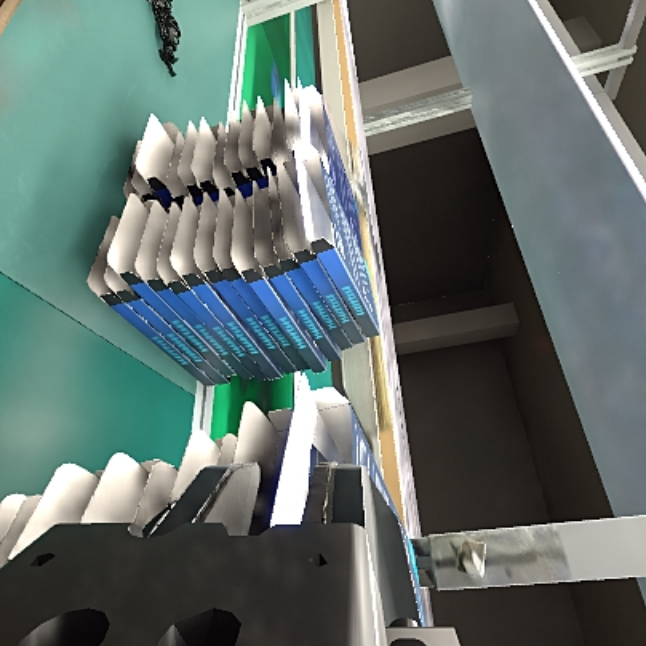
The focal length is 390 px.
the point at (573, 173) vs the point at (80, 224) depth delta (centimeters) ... 24.8
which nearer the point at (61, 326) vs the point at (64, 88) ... point at (61, 326)
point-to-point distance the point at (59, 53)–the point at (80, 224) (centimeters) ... 15.7
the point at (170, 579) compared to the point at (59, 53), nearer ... point at (170, 579)
